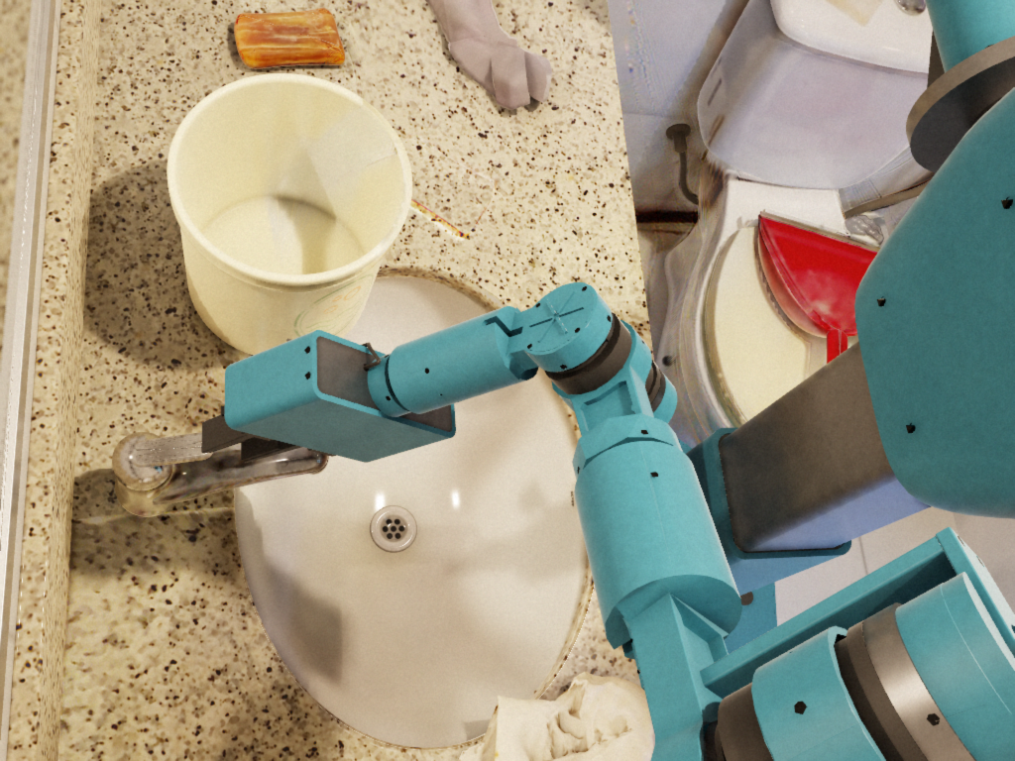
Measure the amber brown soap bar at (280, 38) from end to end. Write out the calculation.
Real span ≈ 10.6 cm
Endpoints: (236, 41), (339, 36)
Apparent span = √((339 − 236)² + (41 − 36)²) = 103 px
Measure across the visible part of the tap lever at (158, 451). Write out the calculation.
Real span ≈ 7.1 cm
Endpoints: (116, 475), (193, 433)
Apparent span = √((193 − 116)² + (475 − 433)²) = 88 px
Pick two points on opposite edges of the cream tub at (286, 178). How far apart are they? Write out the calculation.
Real span ≈ 18.9 cm
Endpoints: (180, 229), (412, 185)
Apparent span = √((412 − 180)² + (229 − 185)²) = 236 px
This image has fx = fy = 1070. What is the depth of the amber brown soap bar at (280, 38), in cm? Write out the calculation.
Depth = focal length × real span ÷ apparent span = 1070 × 10.6 ÷ 103 = 110.1 cm
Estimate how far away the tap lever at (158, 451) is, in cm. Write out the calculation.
Depth = focal length × real span ÷ apparent span = 1070 × 7.1 ÷ 88 = 86.3 cm
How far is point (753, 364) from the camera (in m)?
1.66
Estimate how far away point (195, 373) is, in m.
0.97
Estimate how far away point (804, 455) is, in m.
0.97
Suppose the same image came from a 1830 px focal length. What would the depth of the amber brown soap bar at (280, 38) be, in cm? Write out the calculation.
Depth = focal length × real span ÷ apparent span = 1830 × 10.6 ÷ 103 = 188.3 cm
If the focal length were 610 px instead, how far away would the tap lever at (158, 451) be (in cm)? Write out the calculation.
Depth = focal length × real span ÷ apparent span = 610 × 7.1 ÷ 88 = 49.2 cm
